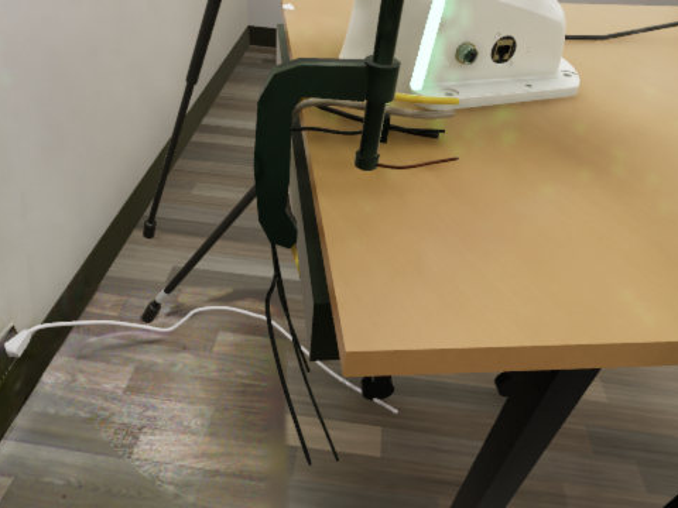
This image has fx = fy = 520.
The camera sees point (490,402) at a depth of 1143 mm.
In the real scene, point (667,490) and point (346,254) are separated by 1082 mm, point to point.
In camera coordinates, point (346,254) has a depth of 283 mm.
In this image, the depth of point (521,414) is roughly 461 mm.
The distance from the camera to point (339,219) is 308 mm.
The photo places point (377,392) at a depth of 1102 mm.
Given point (667,490) and point (444,154), the farther one from the lens is point (667,490).
The distance of point (339,219) from point (490,402) is about 963 mm.
